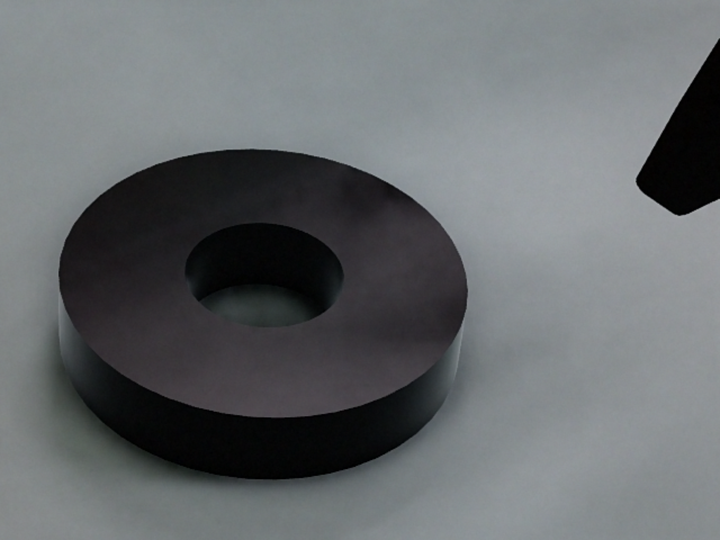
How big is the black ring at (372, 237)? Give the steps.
Physical span: about 7.9 cm
Edges: (58, 313), (465, 313)
Apparent span = 465 - 58 = 407 px
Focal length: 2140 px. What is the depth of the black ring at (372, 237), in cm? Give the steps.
Distance from the camera = focal length * physical span / apparent span = 2140 * 7.9 / 407 = 41.5 cm
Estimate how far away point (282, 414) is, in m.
0.397
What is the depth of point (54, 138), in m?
0.481
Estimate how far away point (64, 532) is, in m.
0.393
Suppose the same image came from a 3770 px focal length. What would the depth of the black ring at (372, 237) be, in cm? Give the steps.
Distance from the camera = focal length * physical span / apparent span = 3770 * 7.9 / 407 = 73.2 cm
